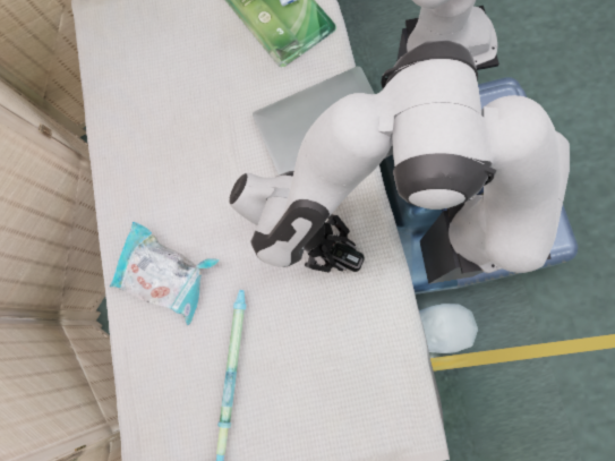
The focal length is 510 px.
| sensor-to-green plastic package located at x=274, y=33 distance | 131 centimeters |
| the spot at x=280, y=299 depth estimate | 122 centimeters |
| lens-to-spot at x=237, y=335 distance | 119 centimeters |
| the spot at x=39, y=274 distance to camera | 150 centimeters |
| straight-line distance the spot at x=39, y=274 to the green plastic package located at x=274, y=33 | 98 centimeters |
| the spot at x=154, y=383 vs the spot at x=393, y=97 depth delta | 57 centimeters |
